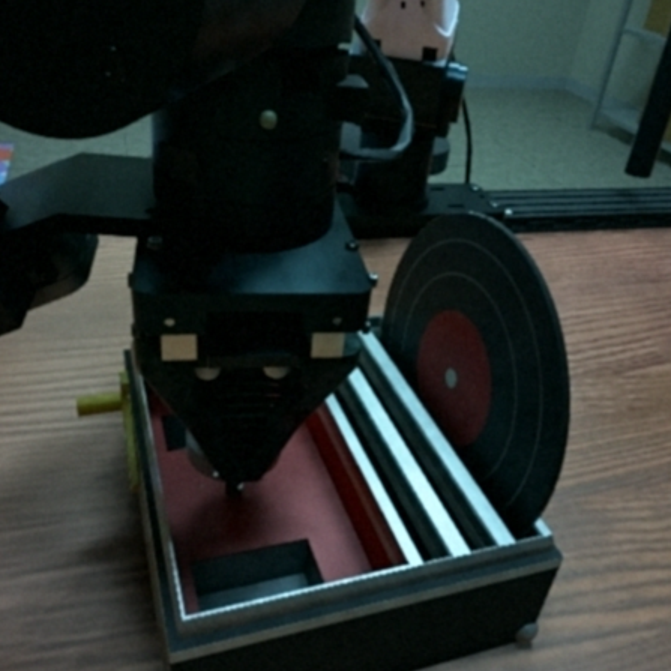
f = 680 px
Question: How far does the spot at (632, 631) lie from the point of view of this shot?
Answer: The picture puts the spot at (632, 631) at a depth of 0.284 m.

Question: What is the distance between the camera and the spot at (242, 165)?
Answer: From the look of it, the spot at (242, 165) is 0.181 m from the camera.

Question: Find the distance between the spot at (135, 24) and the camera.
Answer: From where the picture was taken, the spot at (135, 24) is about 0.096 m away.

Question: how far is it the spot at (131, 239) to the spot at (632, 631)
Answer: Measured point to point, the spot at (131, 239) and the spot at (632, 631) are 0.423 m apart.

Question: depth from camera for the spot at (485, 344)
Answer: The depth of the spot at (485, 344) is 0.267 m.

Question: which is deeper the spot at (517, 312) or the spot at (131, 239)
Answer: Ranking the spot at (517, 312) and the spot at (131, 239) by depth, the farther comes out as the spot at (131, 239).

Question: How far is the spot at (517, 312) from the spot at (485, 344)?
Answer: The Euclidean distance from the spot at (517, 312) to the spot at (485, 344) measures 0.023 m.

